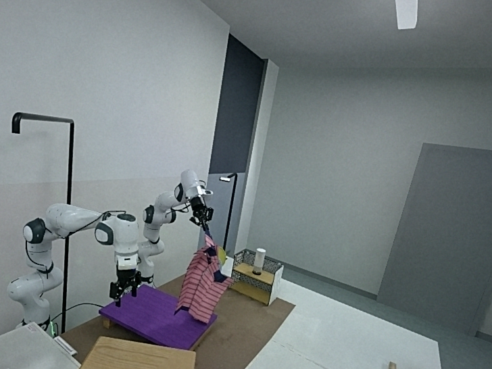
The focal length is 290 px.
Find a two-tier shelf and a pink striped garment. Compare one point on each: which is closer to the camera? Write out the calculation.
Two-tier shelf: pixel (267, 282), depth ≈ 194.4 cm
Pink striped garment: pixel (203, 311), depth ≈ 145.7 cm
Comparison: 145.7 < 194.4
Answer: pink striped garment
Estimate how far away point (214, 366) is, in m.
1.363
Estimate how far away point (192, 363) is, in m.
0.929
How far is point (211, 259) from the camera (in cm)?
138.6
